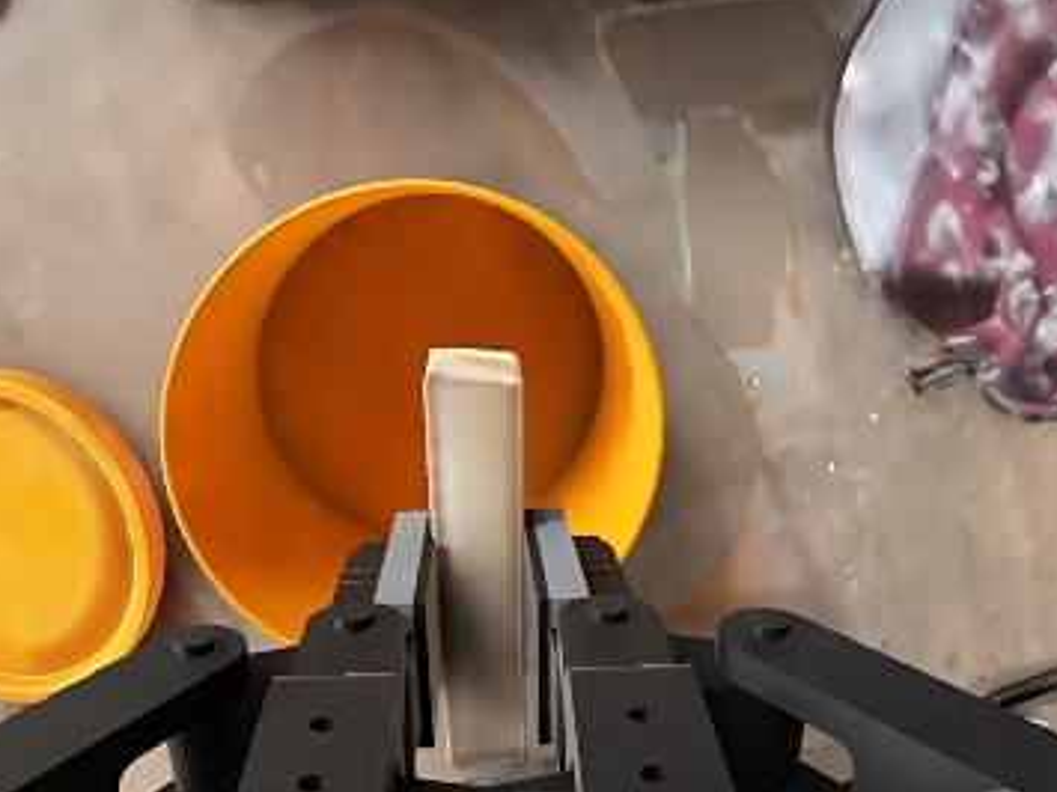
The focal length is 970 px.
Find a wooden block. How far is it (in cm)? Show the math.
Pixel: (474, 683)
Edges: (472, 348), (477, 767)
Apparent span = √((477 − 472)² + (767 − 348)²) = 419 px
Actual span ≈ 6.7 cm
Depth = focal length × actual span ÷ apparent span = 970 × 6.7 ÷ 419 = 15.5 cm
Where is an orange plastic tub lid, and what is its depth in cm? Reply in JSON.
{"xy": [31, 573], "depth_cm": 30.4}
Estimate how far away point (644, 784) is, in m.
0.073
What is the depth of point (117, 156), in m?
0.274
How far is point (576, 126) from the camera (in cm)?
27.3
